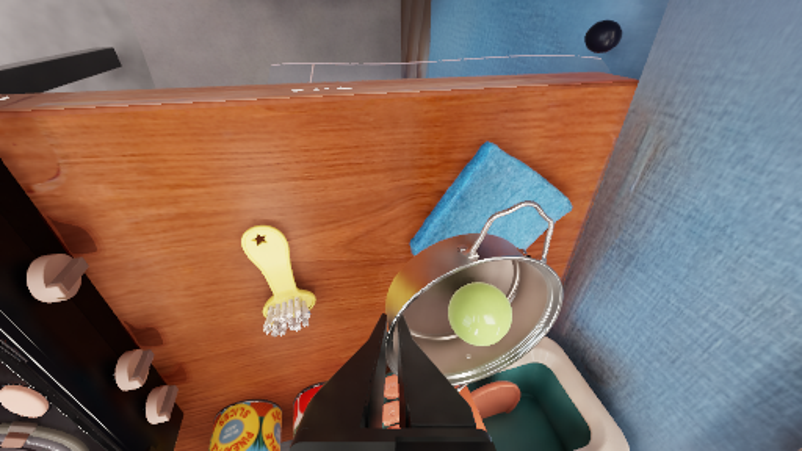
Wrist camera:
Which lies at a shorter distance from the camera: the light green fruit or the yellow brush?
the light green fruit

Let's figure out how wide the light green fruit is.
0.032 metres

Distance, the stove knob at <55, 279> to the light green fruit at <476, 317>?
0.229 metres

